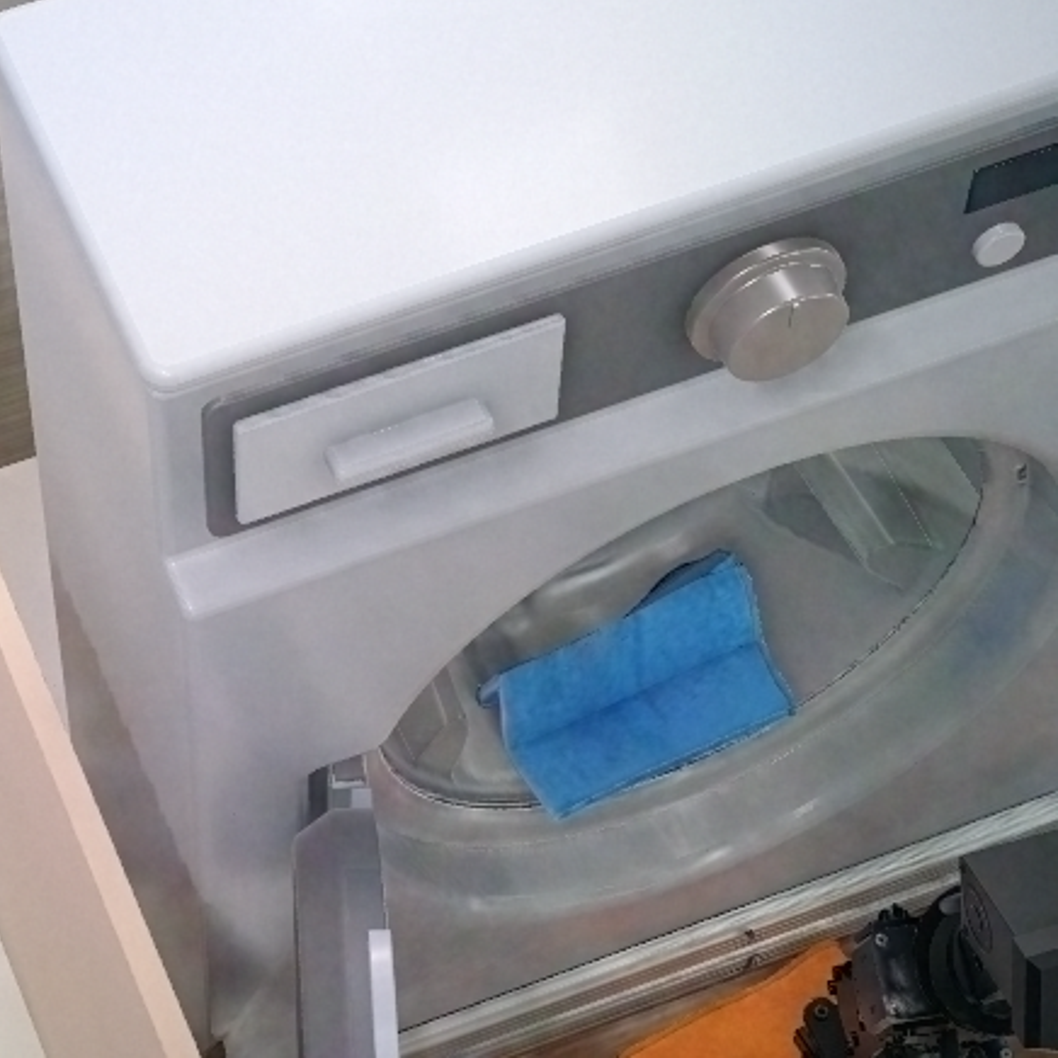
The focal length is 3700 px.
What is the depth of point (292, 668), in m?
1.129
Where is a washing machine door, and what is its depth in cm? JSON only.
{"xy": [333, 937], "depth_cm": 107.6}
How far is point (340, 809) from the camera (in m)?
1.155
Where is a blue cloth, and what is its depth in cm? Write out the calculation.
Position in the image: (552, 704)
Opposite edges: (505, 744), (761, 629)
Apparent span = sqrt((761 - 505)^2 + (744 - 629)^2) = 281 px
True span: about 10.6 cm
Distance from the camera = focal length * true span / apparent span = 3700 * 10.6 / 281 = 139.6 cm
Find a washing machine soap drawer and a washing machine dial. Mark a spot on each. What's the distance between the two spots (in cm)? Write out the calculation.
Washing machine soap drawer: at (484, 379), depth: about 105.7 cm
Washing machine dial: at (753, 328), depth: about 106.0 cm
Offset across the image: about 7.9 cm
Depth offset = 106.0 - 105.7 = 0.3 cm
Total distance = sqrt(offset across the image^2 + depth offset^2) = sqrt(7.9^2 + 0.3^2) = 7.9 cm
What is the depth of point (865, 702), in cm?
135.9
